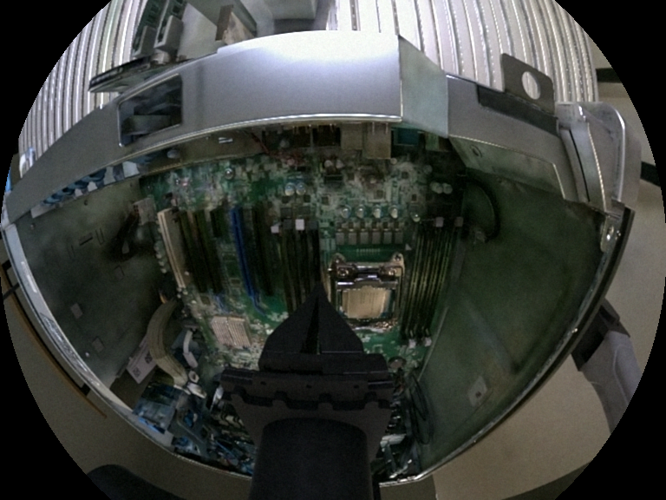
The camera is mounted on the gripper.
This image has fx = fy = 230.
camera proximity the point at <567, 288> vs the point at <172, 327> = the point at <567, 288>
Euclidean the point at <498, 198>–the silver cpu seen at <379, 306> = 6 inches
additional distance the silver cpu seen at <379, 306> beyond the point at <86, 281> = 5 inches
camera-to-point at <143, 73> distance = 3 inches
